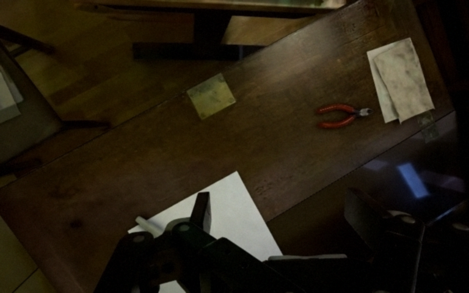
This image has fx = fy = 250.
How would the gripper need to translate, in its own coordinates, for its tips to touch pixel x=323, y=71, in mm? -> 172 millimeters right, 96 millimeters up, 402 millimeters forward
Tell me whether the red handled pliers at x=349, y=119 or pixel x=214, y=169 is closer to the end effector's fingertips. -> pixel x=214, y=169
In image terms, is pixel x=111, y=166 left of the end effector? Yes or no? -> yes
Project the fingertip-to-pixel x=111, y=166 vector onto the approach axis: how long is it, in mm? -> 316 millimeters
